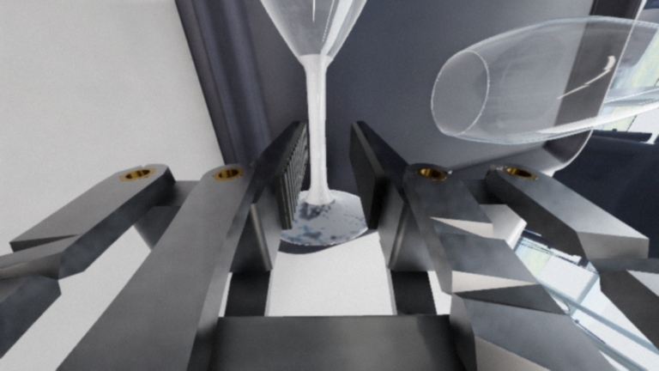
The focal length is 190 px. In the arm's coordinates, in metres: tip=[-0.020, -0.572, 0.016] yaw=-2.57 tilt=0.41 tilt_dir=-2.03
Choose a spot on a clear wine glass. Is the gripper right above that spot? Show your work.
Clear wine glass: pixel (504, 107)
Spot straight below the gripper: (312, 136)
Offset right in the image ≈ 0.108 m
Offset up in the image ≈ 0.018 m
Image right, in the arm's axes = (cos(yaw), sin(yaw)) = (cos(-2.57), sin(-2.57)) = (-0.841, -0.541)
Image up, in the arm's axes = (-sin(yaw), cos(yaw)) = (0.541, -0.841)
Move = offset right × image right + offset up × image up = 0.108 × (-0.841, -0.541) + 0.018 × (0.541, -0.841) = (-0.081, -0.074) m
New position = tip + move = (-0.020, -0.572) + (-0.081, -0.074) = (-0.101, -0.646) m
Distance to move = √((-0.081)² + (-0.074)²) = 0.110 m
Lined up (within 0.02 m)? 0.110 ≥ 0.02, so no
